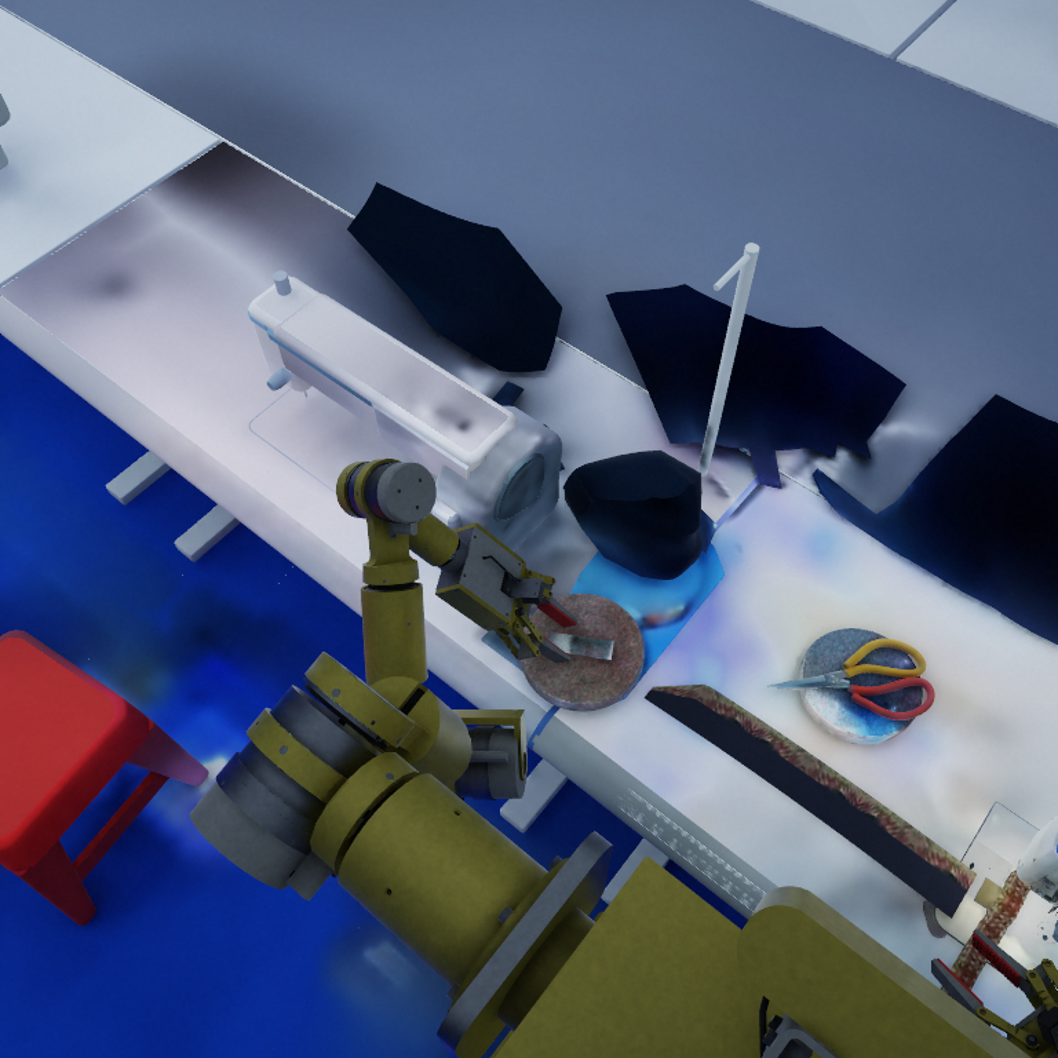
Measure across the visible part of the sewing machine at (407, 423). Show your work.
Real span ≈ 48.4 cm
Endpoints: (256, 333), (553, 509)
Span in pixels = √((553 − 256)² + (509 − 333)²) = 345 px
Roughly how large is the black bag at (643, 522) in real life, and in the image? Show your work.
Real span ≈ 17.5 cm
Endpoints: (622, 454), (662, 579)
Span in pixels = √((662 − 622)² + (579 − 454)²) = 131 px
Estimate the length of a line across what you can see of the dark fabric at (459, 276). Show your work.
Real span ≈ 18.6 cm
Endpoints: (419, 312), (506, 237)
Span in pixels = √((506 − 419)² + (312 − 237)²) = 115 px
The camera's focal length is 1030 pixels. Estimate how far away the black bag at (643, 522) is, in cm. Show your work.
Distance from the camera = focal length × real span / span in pixels = 1030 × 17.5 / 131 = 137.6 cm
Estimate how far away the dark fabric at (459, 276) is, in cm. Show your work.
Distance from the camera = focal length × real span / span in pixels = 1030 × 18.6 / 115 = 166.6 cm
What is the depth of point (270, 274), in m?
1.74
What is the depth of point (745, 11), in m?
2.15
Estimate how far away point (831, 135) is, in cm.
192.4
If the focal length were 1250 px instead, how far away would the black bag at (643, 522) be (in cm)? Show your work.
Distance from the camera = focal length × real span / span in pixels = 1250 × 17.5 / 131 = 167.0 cm
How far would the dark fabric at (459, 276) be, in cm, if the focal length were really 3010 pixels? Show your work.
Distance from the camera = focal length × real span / span in pixels = 3010 × 18.6 / 115 = 486.8 cm
